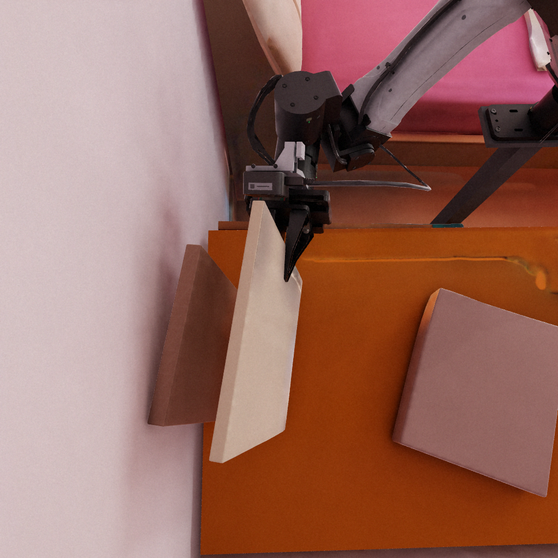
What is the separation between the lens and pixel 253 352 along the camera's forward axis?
34.6 cm

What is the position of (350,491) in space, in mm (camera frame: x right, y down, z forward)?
(103, 309, 558)

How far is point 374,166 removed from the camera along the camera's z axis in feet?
4.71

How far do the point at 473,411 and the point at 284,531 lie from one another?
318 mm

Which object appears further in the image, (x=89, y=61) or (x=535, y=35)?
(x=535, y=35)

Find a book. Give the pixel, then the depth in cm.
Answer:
(260,363), 37.3 cm

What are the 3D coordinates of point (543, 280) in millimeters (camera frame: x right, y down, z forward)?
(455, 2, 662)

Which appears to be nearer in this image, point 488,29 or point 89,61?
point 89,61

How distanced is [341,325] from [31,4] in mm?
537

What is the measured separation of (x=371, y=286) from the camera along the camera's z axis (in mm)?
652

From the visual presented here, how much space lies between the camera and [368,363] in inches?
24.15

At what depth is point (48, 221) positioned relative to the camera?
0.683ft

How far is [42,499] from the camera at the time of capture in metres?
0.20

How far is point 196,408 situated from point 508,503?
0.48 metres

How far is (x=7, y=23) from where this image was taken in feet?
0.59

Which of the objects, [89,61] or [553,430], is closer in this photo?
[89,61]

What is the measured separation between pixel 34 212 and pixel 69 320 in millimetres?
66

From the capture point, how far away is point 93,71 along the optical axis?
10.56 inches
